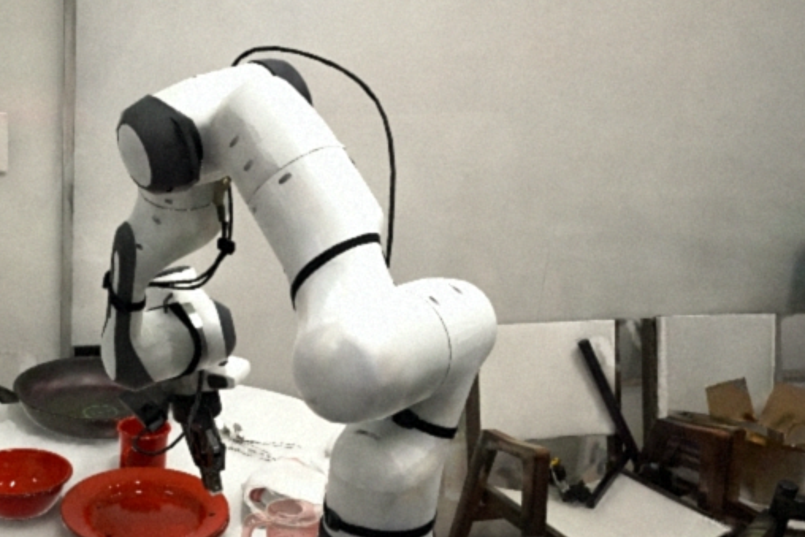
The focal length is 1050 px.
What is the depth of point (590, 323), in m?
2.735
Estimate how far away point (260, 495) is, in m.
1.704
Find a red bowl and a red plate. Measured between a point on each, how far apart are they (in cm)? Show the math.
Red bowl: pixel (35, 480), depth ≈ 170.7 cm
Red plate: pixel (119, 514), depth ≈ 163.3 cm
Gap across the image ≈ 15.4 cm
Depth gap = 170.7 − 163.3 = 7.4 cm
Distance = √(gap across the image² + depth gap²) = √(15.4² + 7.4²) = 17.1 cm
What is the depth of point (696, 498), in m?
2.630
